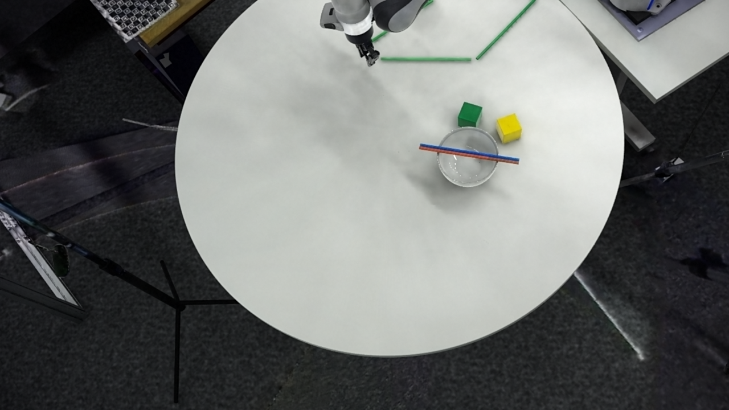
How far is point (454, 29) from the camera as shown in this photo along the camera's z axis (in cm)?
193.8

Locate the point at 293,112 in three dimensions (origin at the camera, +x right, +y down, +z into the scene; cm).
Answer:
(-19.7, -25.5, 191.7)

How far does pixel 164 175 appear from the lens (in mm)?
2743

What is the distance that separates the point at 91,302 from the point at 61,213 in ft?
1.327

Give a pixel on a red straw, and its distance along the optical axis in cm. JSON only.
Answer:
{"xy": [430, 148], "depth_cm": 172.3}

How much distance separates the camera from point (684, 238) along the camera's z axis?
238.0 centimetres

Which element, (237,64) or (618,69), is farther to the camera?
(618,69)

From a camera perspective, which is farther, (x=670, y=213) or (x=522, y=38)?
(x=670, y=213)

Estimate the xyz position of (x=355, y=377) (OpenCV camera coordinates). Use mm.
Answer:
(-32, 587, 2368)

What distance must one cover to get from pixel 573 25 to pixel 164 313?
1703 millimetres

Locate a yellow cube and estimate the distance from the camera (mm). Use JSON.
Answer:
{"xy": [506, 123], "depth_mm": 1762}

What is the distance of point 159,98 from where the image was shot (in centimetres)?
287.4

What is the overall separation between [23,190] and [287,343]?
4.232 feet

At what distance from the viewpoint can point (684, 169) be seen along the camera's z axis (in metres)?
1.859

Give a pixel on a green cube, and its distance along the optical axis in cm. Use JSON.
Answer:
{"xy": [469, 110], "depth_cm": 179.0}

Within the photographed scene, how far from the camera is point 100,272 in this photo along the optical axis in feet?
8.645

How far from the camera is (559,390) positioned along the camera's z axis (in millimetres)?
2264

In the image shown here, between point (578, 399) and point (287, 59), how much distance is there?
1.411 meters

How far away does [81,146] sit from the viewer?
9.330 ft

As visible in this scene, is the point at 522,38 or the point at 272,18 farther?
the point at 272,18
